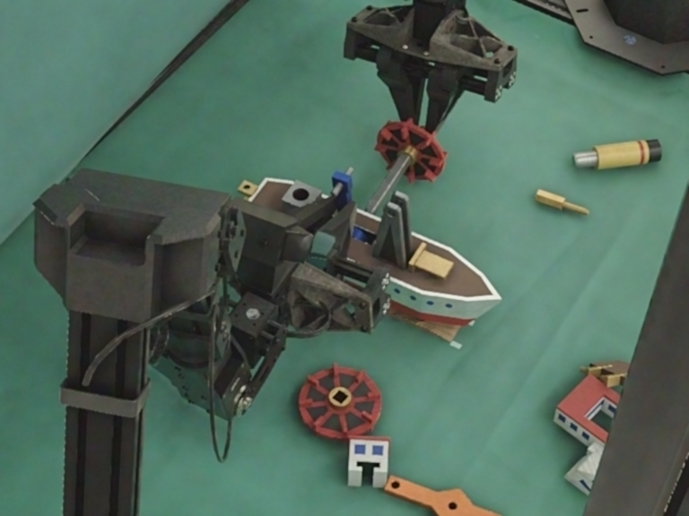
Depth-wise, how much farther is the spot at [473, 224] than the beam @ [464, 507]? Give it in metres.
0.19 meters.
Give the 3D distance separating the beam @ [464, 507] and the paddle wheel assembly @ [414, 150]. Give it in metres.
Approximately 0.34 meters.
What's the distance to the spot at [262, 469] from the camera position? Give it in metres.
Maybe 1.12 meters.
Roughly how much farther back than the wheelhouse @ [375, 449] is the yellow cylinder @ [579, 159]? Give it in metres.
0.21 meters behind.
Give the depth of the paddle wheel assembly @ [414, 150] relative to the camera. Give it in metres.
The camera is 1.27 meters from the paddle wheel assembly @ [414, 150].
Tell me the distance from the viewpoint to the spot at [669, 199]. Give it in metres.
It's about 1.31 meters away.
